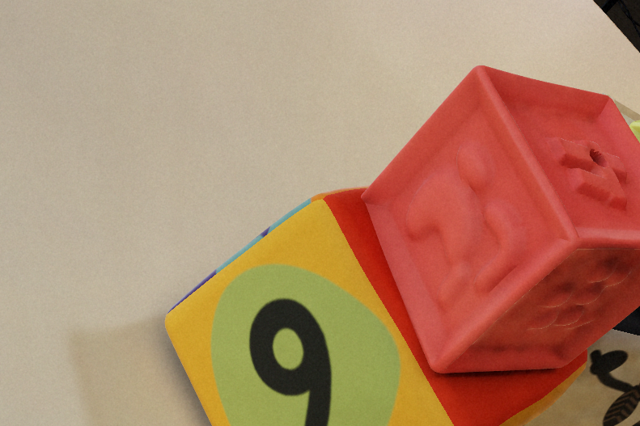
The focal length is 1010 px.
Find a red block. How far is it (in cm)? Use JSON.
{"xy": [502, 196], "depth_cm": 23.6}
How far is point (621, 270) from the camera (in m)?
0.248
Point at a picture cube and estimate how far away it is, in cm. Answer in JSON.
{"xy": [294, 300], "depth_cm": 26.8}
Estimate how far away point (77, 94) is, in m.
0.348
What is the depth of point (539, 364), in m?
0.274
